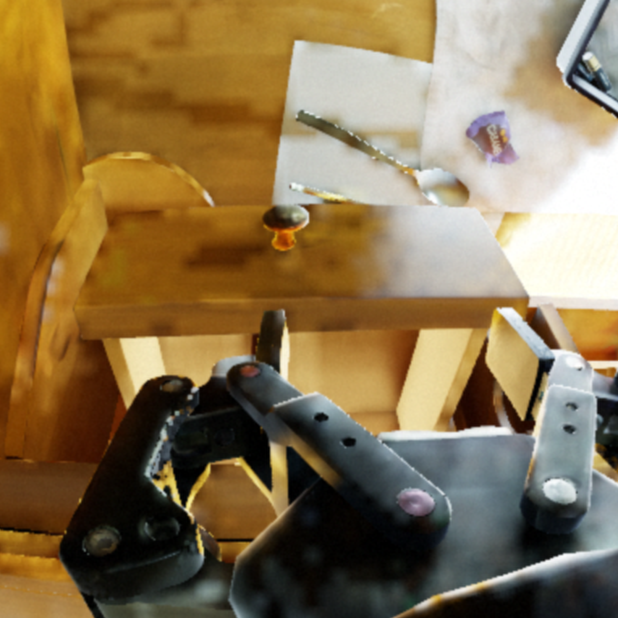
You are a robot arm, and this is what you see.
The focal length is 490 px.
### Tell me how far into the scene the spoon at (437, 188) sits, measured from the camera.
Somewhere near 52.8 cm.

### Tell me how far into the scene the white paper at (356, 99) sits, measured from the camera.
Somewhere near 46.1 cm.

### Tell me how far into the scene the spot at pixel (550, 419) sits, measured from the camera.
Somewhere near 8.8 cm.

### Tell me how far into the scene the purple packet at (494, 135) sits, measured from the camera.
Somewhere near 47.2 cm.

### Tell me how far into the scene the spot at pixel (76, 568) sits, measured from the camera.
Somewhere near 6.1 cm.

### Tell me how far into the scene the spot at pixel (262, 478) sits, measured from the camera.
Somewhere near 11.2 cm.

